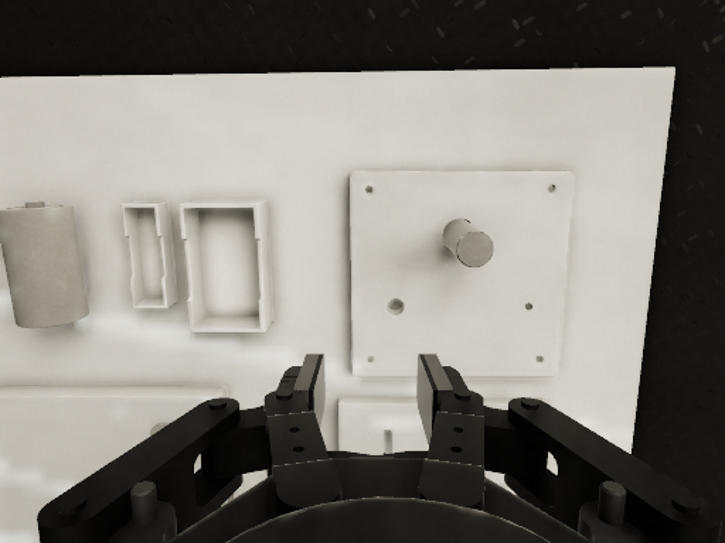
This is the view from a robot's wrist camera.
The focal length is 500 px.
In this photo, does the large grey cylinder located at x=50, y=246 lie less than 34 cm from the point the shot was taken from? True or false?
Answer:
True.
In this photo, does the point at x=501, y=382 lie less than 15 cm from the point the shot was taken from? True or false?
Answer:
False.
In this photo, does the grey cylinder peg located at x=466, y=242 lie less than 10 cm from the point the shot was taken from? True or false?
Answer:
False.
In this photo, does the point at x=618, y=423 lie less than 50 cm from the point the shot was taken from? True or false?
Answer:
True.
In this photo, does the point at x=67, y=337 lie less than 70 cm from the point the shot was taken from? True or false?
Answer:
True.
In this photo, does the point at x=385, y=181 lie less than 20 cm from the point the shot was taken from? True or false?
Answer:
False.
